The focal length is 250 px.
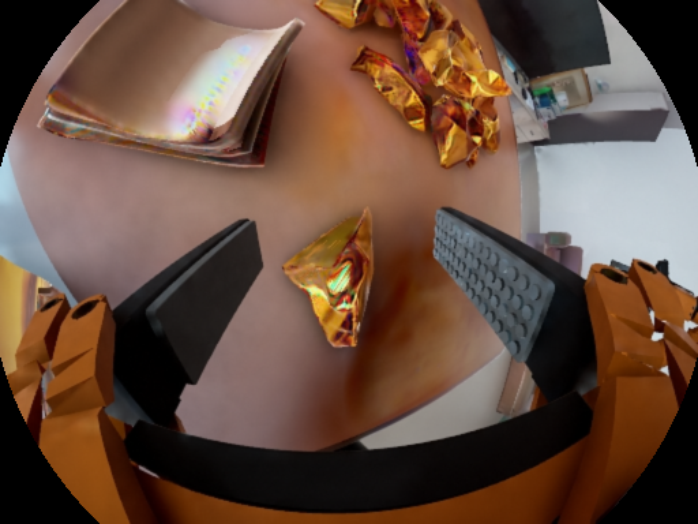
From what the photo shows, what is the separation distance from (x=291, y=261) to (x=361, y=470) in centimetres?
16.3

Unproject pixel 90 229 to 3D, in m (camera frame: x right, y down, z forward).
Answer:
(-0.158, -0.020, 0.092)

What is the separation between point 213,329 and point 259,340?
0.12 metres

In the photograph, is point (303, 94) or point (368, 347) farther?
point (368, 347)

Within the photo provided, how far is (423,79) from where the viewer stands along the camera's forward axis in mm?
225

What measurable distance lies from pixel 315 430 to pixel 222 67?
301mm

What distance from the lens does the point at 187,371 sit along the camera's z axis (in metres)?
0.04

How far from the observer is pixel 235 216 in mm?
148

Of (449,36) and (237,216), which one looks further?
(449,36)

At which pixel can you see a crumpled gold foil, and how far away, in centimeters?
(443, 38), 17.2 centimeters

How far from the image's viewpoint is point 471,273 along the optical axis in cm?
6.7

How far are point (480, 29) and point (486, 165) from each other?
406 mm

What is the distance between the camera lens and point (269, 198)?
0.522ft

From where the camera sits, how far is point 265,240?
6.34 inches

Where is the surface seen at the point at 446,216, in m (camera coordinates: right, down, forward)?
(0.035, -0.016, 0.084)

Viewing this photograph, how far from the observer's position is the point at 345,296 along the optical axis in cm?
15.4

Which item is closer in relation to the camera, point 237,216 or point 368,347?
point 237,216

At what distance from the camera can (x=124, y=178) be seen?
10.2 centimetres
